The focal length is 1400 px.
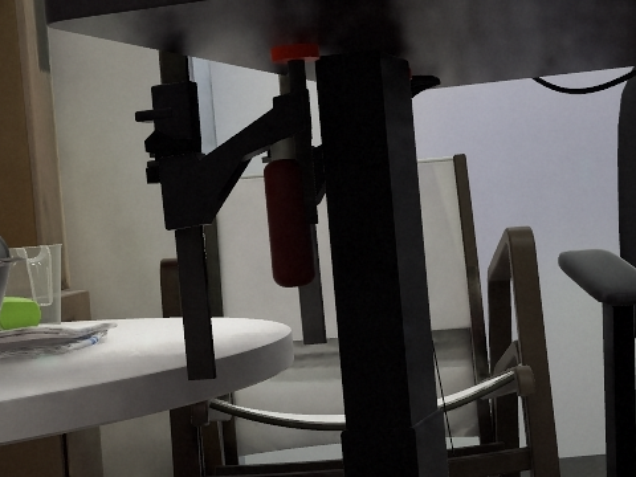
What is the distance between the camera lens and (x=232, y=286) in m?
2.333

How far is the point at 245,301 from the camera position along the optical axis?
2329mm

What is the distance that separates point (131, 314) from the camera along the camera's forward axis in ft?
7.864

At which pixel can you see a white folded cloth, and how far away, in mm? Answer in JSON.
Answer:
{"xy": [0, 345], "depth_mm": 1161}

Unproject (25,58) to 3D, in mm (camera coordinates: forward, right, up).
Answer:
(2092, -434, 267)

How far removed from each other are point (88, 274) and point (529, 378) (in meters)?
0.888

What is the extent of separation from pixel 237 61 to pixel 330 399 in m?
1.504

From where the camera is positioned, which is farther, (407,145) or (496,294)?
(496,294)

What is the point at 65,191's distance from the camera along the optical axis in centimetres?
239.7

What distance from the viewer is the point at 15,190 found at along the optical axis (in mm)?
2055

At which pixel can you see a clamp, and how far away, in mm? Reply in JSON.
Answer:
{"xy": [194, 183], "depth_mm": 876}

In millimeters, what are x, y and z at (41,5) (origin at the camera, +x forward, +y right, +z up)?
(2267, -445, 375)

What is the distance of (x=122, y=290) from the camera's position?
2.397m

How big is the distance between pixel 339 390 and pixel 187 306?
59.28 inches

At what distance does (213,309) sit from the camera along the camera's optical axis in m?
2.314

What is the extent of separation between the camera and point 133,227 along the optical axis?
2.395 m

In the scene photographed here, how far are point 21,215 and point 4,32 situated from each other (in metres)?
0.267

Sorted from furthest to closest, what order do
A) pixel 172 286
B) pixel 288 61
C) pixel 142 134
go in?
1. pixel 142 134
2. pixel 172 286
3. pixel 288 61

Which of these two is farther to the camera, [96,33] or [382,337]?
[382,337]
